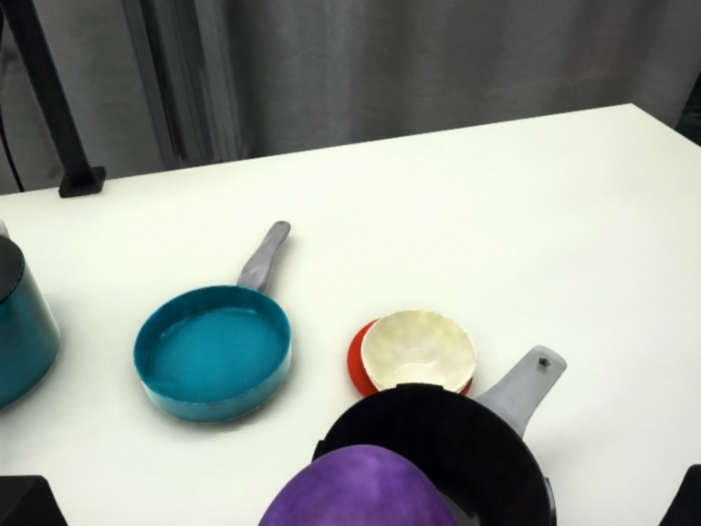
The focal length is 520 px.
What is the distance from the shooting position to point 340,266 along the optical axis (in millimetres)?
487

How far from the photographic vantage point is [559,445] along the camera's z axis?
360mm

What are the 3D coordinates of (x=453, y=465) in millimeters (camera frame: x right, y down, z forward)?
(64, 126, 326)

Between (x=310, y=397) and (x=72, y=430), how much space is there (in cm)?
16.5

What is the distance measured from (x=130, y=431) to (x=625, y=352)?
0.38 metres

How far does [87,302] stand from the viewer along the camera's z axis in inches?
17.55

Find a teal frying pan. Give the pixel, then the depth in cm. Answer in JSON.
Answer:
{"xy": [215, 371], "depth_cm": 39.5}

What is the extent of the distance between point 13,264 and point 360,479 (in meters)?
0.32

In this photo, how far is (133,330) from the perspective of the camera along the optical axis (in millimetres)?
425

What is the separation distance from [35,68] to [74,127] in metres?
0.07

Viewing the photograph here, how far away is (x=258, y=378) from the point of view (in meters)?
0.39

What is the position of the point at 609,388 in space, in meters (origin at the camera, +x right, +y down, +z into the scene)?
(0.197, 0.095, 0.395)

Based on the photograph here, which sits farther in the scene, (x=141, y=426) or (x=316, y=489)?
(x=141, y=426)

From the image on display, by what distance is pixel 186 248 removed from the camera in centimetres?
50.0

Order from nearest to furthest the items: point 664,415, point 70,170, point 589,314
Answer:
point 664,415
point 589,314
point 70,170

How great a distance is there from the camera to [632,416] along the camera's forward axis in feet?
1.24

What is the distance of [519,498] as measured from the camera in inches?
10.94

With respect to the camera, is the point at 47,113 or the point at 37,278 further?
the point at 47,113
